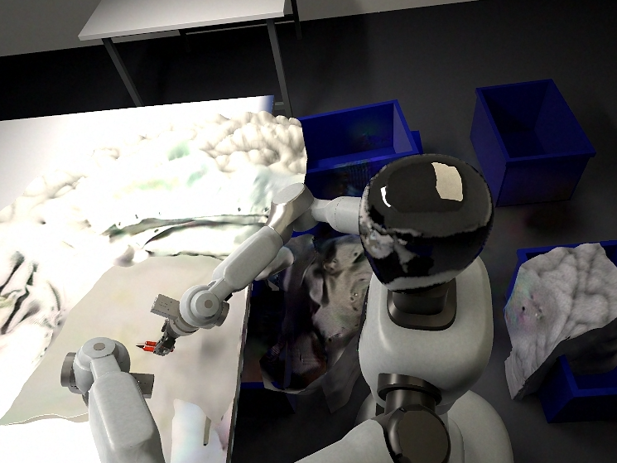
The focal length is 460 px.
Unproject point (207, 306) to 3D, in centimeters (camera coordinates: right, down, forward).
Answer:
(-21.9, 16.1, 99.0)

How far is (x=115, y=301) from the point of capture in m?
1.402

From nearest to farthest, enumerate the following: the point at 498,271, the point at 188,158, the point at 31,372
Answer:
the point at 31,372 < the point at 188,158 < the point at 498,271

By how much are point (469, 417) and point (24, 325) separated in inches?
59.62

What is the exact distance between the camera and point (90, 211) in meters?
1.627

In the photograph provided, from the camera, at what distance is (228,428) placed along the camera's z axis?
3.763 feet

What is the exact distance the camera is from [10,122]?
2.154m

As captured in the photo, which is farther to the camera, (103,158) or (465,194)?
(103,158)

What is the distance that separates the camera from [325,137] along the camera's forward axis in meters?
2.613

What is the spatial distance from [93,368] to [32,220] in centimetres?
115.0

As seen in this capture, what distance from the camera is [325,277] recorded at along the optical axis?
1.828 m

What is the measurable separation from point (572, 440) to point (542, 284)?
25.04 inches

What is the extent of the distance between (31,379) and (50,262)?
42.1 centimetres

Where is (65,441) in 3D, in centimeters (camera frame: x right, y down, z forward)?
(-62.8, 54.2, 118.3)

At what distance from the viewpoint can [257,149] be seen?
5.607 feet

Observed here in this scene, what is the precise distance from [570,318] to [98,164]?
6.014 feet

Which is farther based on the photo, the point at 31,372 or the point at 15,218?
the point at 15,218

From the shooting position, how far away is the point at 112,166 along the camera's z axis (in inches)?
68.10

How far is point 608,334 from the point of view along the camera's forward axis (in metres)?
1.662

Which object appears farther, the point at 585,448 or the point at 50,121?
the point at 50,121

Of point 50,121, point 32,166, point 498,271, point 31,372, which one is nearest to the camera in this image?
point 31,372

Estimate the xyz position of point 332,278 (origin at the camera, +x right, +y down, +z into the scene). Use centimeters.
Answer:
(9.6, 18.8, 181.8)

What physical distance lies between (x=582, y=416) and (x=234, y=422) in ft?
4.600
